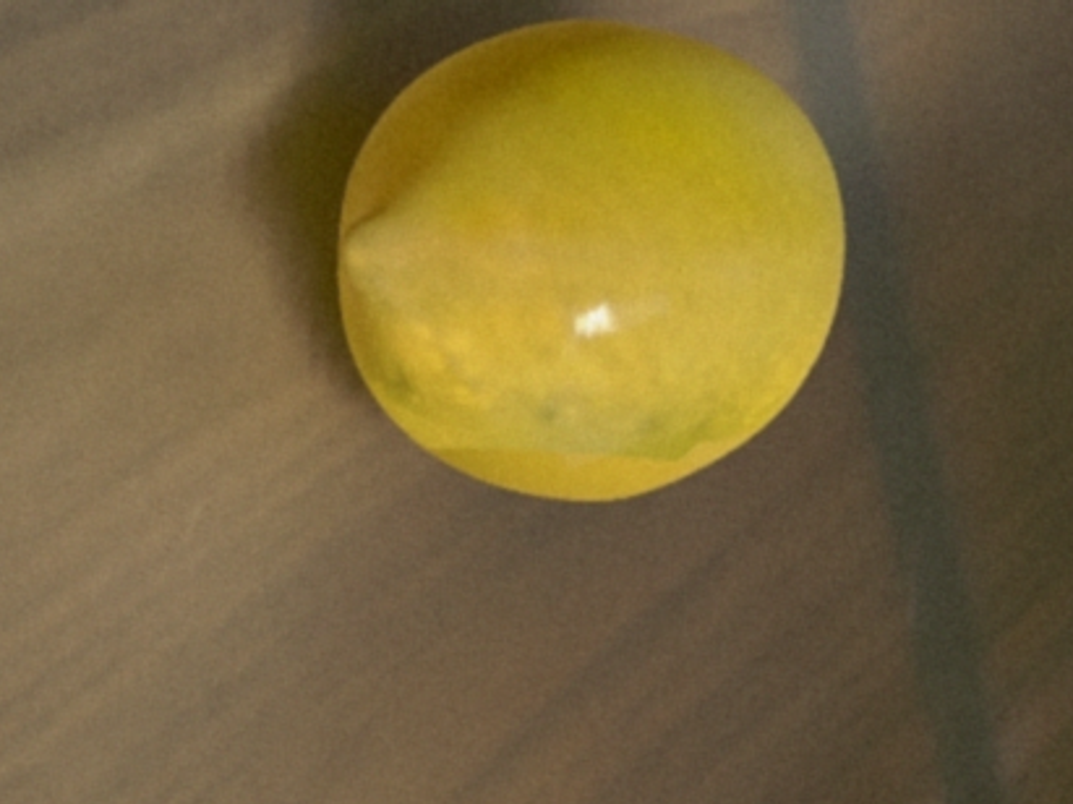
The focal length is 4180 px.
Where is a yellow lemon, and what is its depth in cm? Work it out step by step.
Position in the image: (499, 270)
Endpoints: (591, 20), (591, 500)
Size in the image = 500 - 20 = 480 px
True size ~ 6.1 cm
Depth = focal length * true size / size in the image = 4180 * 6.1 / 480 = 53.1 cm
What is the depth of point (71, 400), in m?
0.51
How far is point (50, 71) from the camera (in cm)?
50.3
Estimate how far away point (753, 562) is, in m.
0.64
